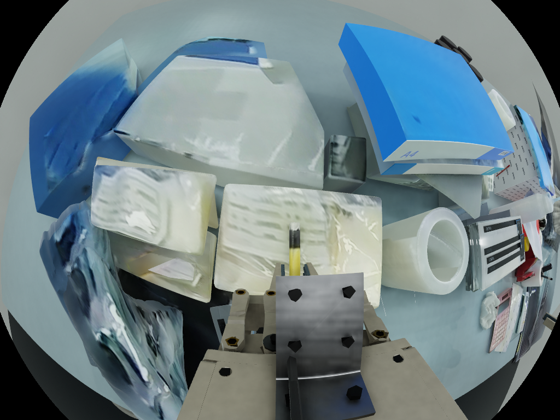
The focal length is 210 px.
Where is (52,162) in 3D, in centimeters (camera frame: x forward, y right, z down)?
(19.7, -41.2, -8.6)

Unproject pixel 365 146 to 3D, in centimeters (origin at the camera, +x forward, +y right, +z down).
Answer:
(25.5, 11.6, -8.7)

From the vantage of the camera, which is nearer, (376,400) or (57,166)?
(376,400)

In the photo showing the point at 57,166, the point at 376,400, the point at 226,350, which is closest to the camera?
the point at 376,400

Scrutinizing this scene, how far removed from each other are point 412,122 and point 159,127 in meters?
0.306

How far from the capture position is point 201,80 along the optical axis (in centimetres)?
26.3

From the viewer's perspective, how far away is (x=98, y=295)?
0.145m

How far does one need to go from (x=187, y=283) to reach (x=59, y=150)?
1.123 ft

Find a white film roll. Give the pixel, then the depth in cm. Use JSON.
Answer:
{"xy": [421, 267], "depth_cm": 18.5}

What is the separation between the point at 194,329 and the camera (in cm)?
26.1

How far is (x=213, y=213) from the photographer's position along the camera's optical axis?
280mm

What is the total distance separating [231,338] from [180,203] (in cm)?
15.4

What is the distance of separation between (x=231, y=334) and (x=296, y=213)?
14.6 cm

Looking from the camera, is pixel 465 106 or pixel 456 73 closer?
pixel 465 106

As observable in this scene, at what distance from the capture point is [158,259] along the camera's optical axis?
0.231m

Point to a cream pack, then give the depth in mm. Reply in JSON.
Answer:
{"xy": [123, 194], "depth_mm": 174}

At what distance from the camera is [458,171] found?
0.207 metres

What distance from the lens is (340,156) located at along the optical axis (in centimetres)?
25.1

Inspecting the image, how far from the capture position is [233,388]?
45 mm

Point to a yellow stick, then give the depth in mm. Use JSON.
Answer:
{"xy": [293, 242], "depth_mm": 193}
